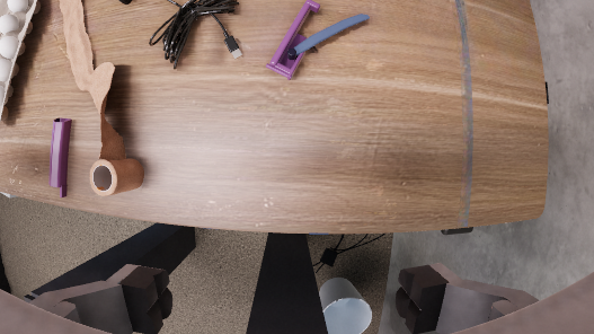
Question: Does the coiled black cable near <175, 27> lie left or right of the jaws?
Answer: left

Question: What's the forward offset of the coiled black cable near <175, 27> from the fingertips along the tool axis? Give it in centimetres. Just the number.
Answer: 29.5

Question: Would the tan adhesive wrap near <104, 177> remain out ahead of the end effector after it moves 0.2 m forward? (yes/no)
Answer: yes

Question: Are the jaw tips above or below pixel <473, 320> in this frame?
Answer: above

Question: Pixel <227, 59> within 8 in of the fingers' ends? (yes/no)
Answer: no

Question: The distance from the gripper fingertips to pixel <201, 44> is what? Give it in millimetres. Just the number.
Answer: 385

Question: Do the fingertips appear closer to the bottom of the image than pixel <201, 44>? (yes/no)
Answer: yes

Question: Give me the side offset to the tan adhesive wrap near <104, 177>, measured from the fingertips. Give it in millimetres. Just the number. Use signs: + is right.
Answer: -249

